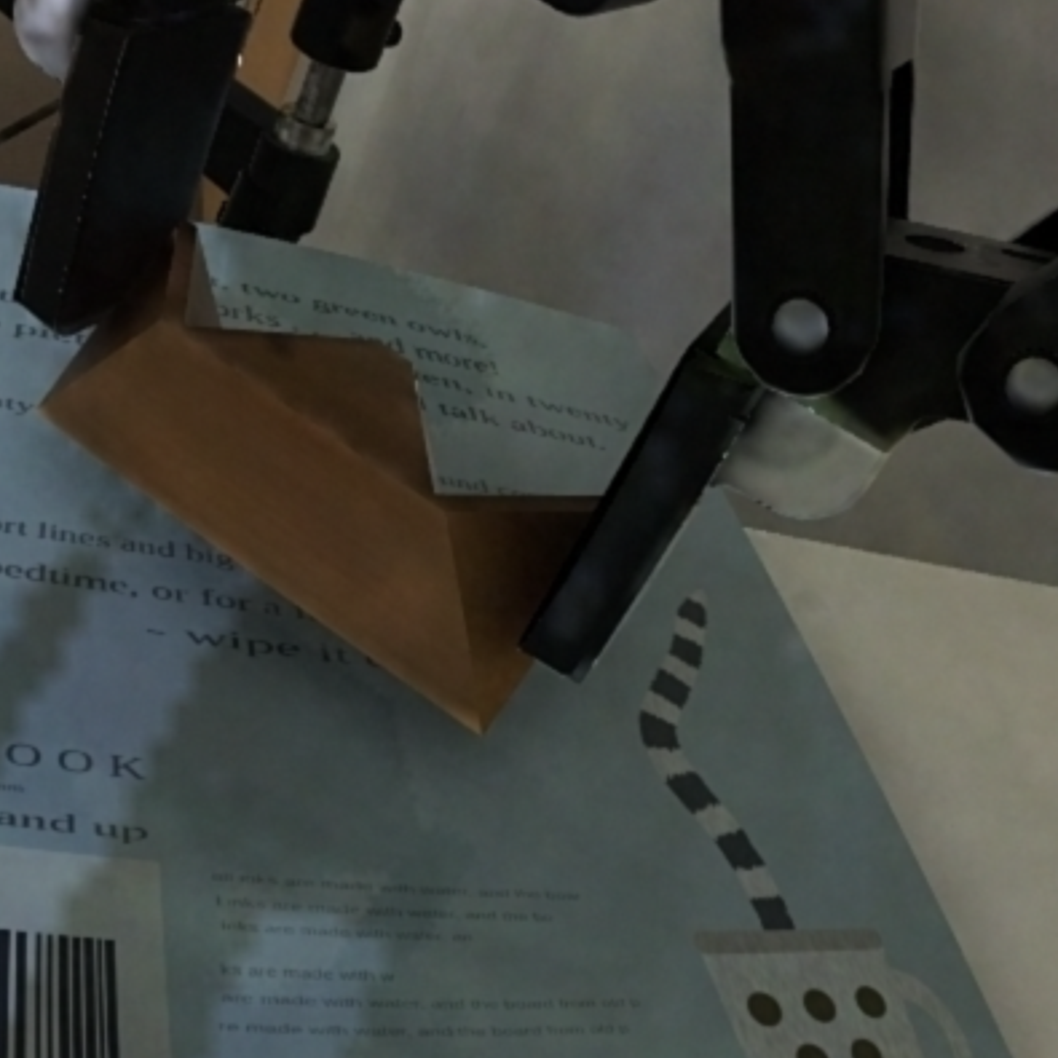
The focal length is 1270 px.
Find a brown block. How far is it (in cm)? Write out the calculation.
Pixel: (274, 429)
Edge pixels: (257, 575), (409, 360)
Span in pixels = sqrt((409 - 257)^2 + (575 - 360)^2) = 263 px
True span ≈ 2.9 cm
Distance = focal length * true span / span in pixels = 1270 * 2.9 / 263 = 14.0 cm
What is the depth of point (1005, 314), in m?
0.09
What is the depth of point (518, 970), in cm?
11.8
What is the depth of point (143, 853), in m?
0.12
